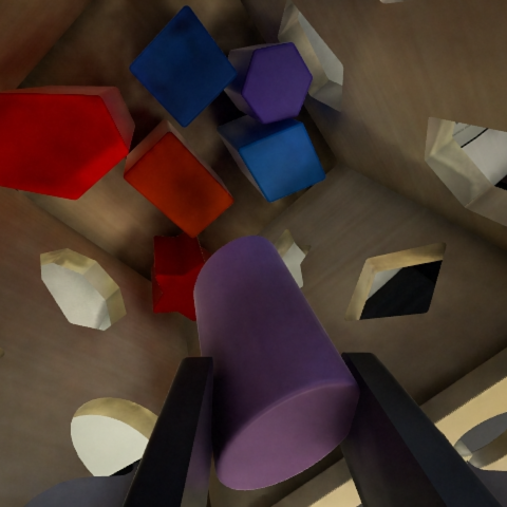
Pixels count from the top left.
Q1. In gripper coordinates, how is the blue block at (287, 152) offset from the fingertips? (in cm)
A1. Right: 0.9 cm, up: 5.9 cm, forward: 5.9 cm.

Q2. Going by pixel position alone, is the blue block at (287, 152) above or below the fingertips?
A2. Above.

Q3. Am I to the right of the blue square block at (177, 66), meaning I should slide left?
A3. Yes.

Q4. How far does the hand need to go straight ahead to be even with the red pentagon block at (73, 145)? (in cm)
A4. 2.8 cm.

